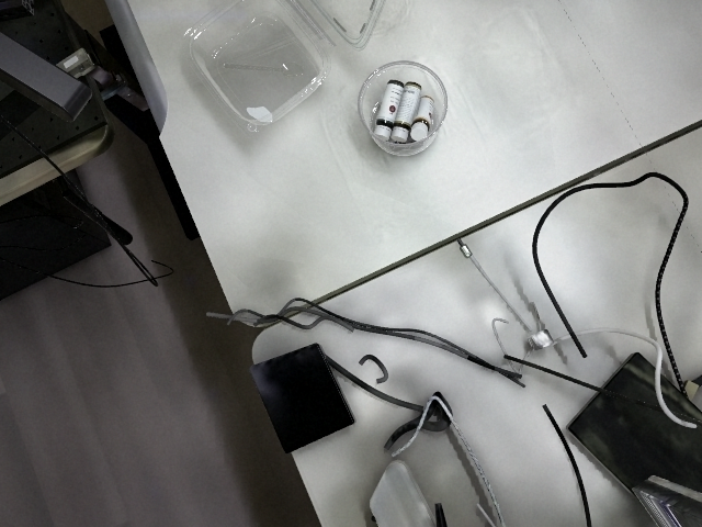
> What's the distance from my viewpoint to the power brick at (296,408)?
Close to 982 mm.
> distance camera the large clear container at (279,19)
Around 1103 mm.
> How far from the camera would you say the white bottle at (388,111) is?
Roughly 1017 mm.
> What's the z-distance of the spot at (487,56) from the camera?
It's about 1066 mm away.
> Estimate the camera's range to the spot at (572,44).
Somewhere near 1055 mm.
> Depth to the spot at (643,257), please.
It's roughly 995 mm from the lens.
